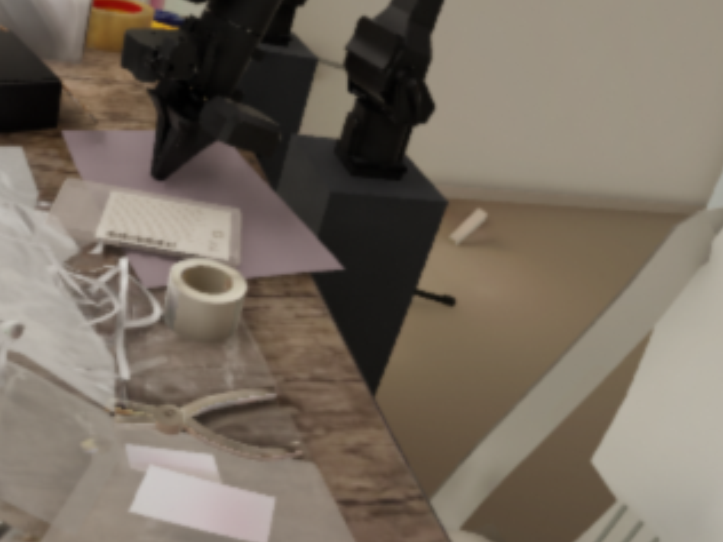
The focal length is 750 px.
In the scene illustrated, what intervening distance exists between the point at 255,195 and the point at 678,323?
17.17 inches

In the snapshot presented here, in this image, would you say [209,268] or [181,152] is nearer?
[209,268]

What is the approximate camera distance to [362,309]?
2.802 ft

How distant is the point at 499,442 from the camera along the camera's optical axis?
0.743 metres

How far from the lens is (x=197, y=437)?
40.9cm

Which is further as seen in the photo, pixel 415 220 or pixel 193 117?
pixel 415 220

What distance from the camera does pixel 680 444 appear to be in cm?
67.4

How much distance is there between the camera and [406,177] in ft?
2.736

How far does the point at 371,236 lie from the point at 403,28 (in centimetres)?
22.1

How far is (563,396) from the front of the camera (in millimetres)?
713

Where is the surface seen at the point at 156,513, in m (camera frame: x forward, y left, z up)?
(0.328, 0.093, -0.113)

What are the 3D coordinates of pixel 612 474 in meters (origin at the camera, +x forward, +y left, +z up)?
(0.712, -0.250, -0.208)

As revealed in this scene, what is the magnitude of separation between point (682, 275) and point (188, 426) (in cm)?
49.4

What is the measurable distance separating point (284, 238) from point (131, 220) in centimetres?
13.1

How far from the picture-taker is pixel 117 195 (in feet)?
1.953

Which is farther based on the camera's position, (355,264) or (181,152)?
(355,264)

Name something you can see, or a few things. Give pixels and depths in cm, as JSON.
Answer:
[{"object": "pliers", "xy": [138, 415], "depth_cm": 40.5}, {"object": "clear plastic bag", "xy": [108, 204], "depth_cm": 57.9}]

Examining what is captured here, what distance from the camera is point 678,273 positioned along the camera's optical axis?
2.221ft
